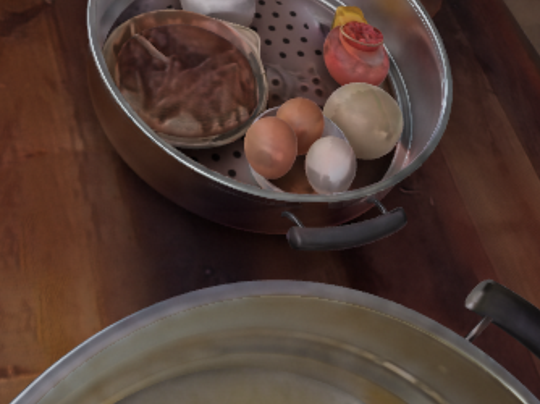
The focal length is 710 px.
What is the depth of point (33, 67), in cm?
67.9
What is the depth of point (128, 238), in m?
0.61
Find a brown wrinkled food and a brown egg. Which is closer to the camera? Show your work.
Brown wrinkled food: at (188, 67), depth ~ 69.0 cm
Brown egg: at (272, 136), depth ~ 61.0 cm
Compare the depths: 61.0 < 69.0
Closer to the camera: brown egg
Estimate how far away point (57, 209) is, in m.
0.60
